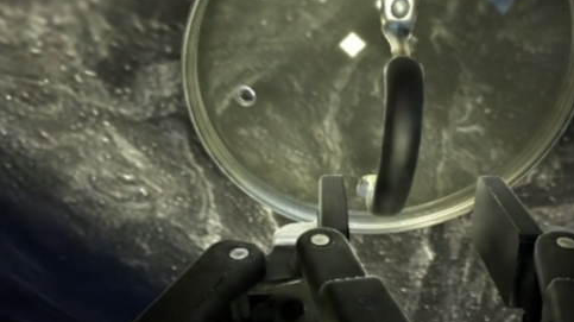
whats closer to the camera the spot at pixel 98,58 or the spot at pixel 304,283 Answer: the spot at pixel 304,283
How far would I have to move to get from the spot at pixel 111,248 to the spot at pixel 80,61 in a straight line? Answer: about 11.8 cm
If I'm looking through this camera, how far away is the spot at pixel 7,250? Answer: about 31.5 cm
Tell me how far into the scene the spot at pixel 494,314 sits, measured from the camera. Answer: about 33.1 cm
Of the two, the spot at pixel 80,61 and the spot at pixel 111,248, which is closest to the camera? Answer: the spot at pixel 80,61
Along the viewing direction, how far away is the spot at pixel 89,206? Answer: about 29.2 cm
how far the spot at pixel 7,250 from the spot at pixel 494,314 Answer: about 29.1 cm
